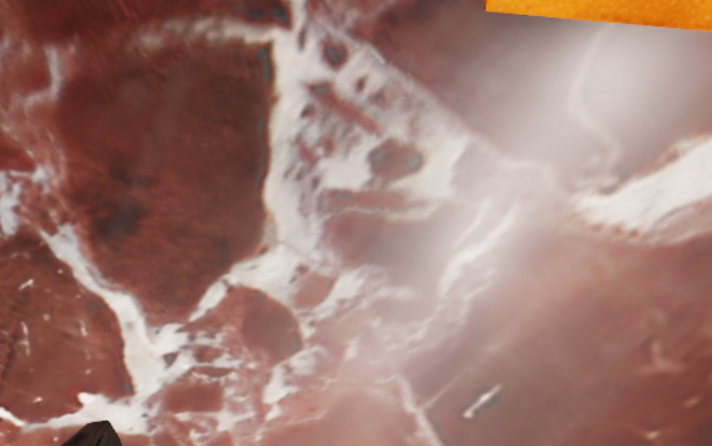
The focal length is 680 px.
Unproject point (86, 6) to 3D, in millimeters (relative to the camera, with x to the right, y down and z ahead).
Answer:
(-60, -48, 155)

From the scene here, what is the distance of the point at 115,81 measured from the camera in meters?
0.17

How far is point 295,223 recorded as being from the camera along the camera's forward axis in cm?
18.2

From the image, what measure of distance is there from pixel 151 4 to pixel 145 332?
9.8 centimetres

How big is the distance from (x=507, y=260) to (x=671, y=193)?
0.04m

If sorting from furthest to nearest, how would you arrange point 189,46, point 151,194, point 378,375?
point 378,375
point 151,194
point 189,46

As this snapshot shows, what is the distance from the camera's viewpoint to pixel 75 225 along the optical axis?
18.8 cm

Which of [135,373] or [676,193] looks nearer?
[676,193]

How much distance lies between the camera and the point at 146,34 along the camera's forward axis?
158 mm

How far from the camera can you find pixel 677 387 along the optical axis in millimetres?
204

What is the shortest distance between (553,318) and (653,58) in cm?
7.8

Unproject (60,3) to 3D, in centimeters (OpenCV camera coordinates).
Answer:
(-6.5, -4.9, 15.5)

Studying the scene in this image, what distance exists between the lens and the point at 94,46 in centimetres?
16.0

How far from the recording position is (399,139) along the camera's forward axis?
16.7cm

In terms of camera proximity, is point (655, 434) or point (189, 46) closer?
point (189, 46)

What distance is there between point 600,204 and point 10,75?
14.7cm

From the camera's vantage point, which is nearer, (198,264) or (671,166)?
(671,166)

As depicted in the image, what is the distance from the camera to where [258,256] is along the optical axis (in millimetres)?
189

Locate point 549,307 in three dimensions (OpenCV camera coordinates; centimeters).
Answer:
(5.5, 2.4, 19.1)

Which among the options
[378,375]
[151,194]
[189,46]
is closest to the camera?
[189,46]

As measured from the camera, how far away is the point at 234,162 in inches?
6.85

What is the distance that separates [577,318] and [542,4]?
9.9 centimetres

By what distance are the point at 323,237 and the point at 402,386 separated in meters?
0.06
